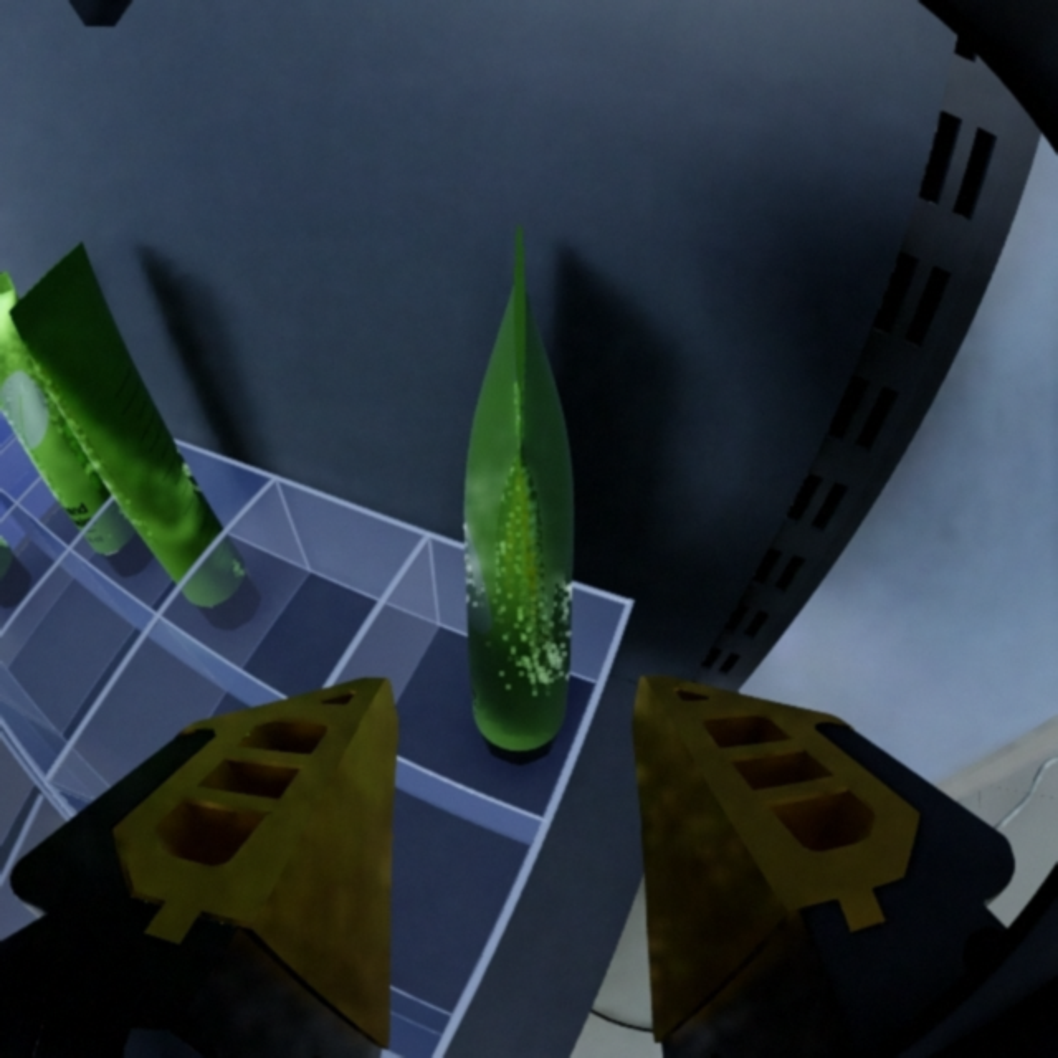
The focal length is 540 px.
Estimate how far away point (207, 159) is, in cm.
9.0
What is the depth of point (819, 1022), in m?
0.025
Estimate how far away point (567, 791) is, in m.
0.162
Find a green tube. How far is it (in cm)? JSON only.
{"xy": [506, 678], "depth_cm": 10.1}
